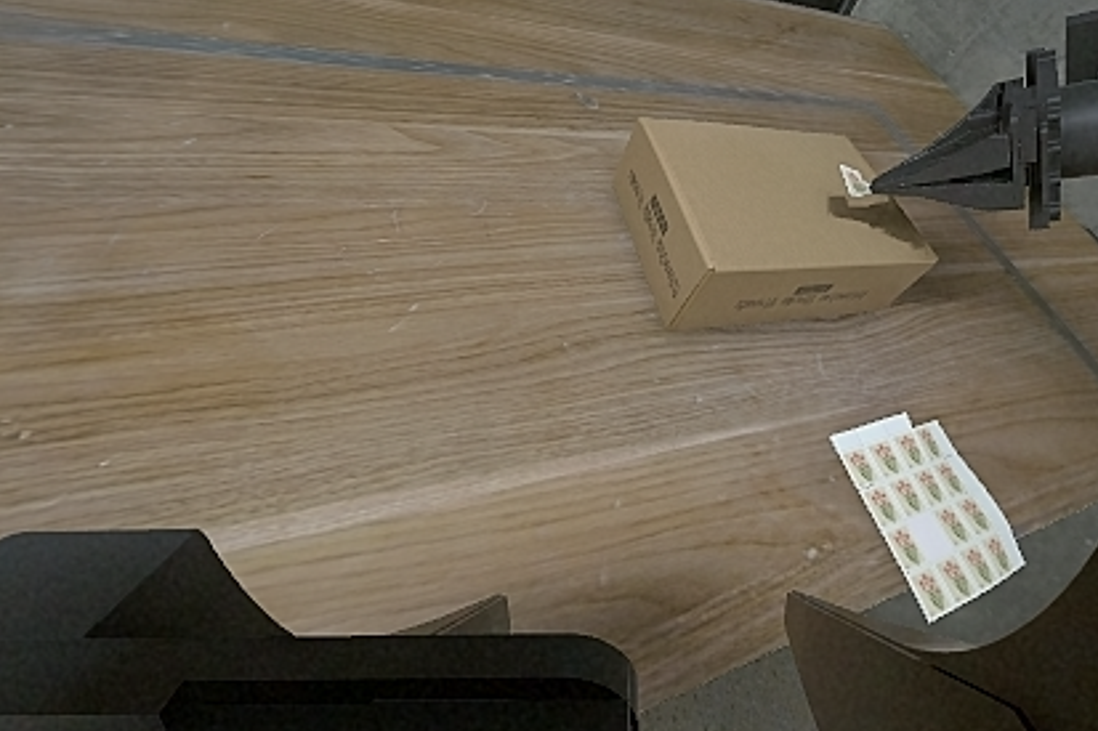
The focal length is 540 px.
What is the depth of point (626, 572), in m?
0.273
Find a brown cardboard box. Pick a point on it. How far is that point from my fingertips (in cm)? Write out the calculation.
Where the fingertips would meet: at (646, 607), depth ≈ 14.5 cm
Brown cardboard box: at (774, 195), depth ≈ 38.7 cm
Forward = object depth - fingertip depth = 38.7 - 14.5 = 24.2 cm
Right of the fingertips ≈ 10.3 cm
Down from the fingertips ≈ -15.1 cm
Straight-line distance = sqrt(forward^2 + right^2 + down^2) = sqrt(24.2^2 + 10.3^2 + (-15.1)^2) = 30.3 cm
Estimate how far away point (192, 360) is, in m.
0.268
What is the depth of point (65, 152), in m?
0.311
